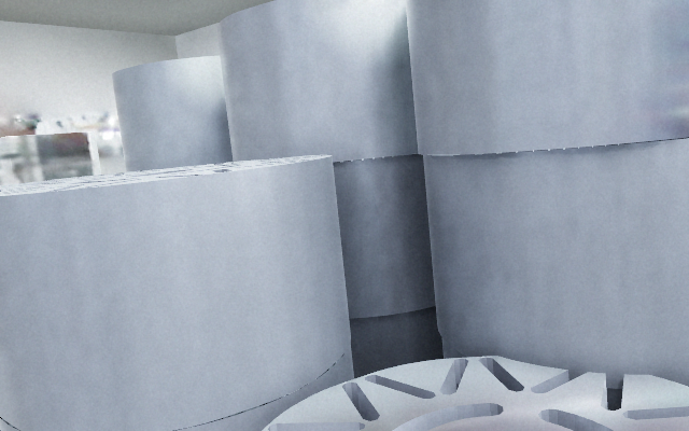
Prompt: What's the camera depth reading for pixel [122, 95], in cm? Number only.
Response: 21.3

Prompt: What's the camera depth reading for pixel [407, 65], in cm? Number only.
Response: 14.3

Prompt: What's the camera depth reading for pixel [333, 196], in cm? Number only.
Response: 12.0

